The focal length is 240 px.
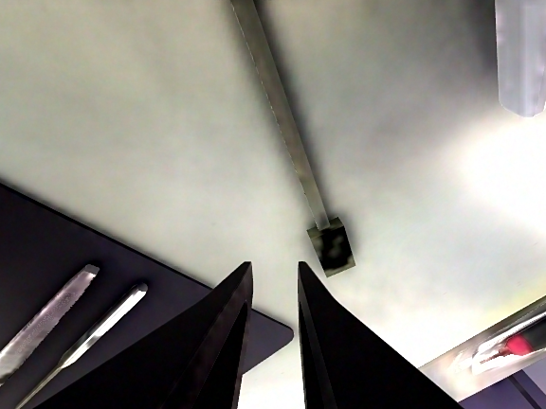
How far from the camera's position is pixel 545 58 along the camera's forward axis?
0.065 m

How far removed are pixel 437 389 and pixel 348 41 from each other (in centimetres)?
11.3

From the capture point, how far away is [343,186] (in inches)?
5.24

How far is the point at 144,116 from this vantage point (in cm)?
10.2

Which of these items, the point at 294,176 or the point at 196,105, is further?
the point at 294,176

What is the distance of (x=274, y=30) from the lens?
0.092 m

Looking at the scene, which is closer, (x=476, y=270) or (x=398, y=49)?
(x=398, y=49)

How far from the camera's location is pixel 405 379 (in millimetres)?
35

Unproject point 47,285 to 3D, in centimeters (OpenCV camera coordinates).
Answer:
(-11.7, 4.2, 13.5)

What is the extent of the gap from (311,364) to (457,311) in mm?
236

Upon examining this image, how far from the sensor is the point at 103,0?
3.27 inches

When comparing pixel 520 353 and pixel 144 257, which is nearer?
pixel 144 257

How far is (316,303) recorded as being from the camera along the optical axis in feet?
0.195

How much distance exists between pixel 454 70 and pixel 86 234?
191 millimetres

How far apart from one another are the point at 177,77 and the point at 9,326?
168mm

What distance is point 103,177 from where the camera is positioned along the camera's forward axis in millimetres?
113

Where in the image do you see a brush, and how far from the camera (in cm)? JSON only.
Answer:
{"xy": [331, 234], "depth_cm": 13.7}

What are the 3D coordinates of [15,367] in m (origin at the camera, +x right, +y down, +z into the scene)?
(-0.152, 0.097, 0.155)

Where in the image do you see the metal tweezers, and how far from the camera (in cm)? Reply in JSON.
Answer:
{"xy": [40, 328], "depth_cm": 14.1}
